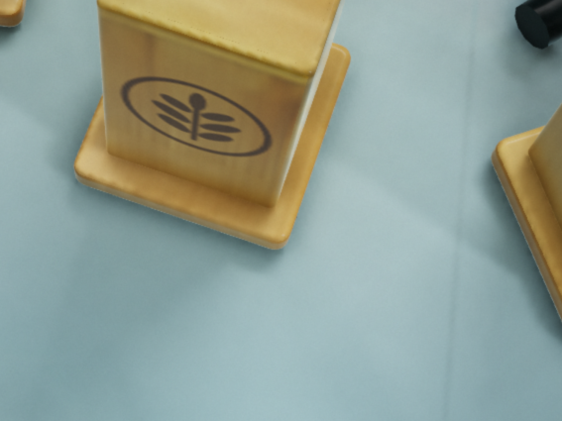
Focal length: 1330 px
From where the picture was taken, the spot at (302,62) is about 245 mm away.
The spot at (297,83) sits 248 mm from the camera.
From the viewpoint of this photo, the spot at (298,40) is 246 mm away.
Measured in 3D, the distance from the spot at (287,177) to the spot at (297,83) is 71 mm.
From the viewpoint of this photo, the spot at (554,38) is 336 mm away.
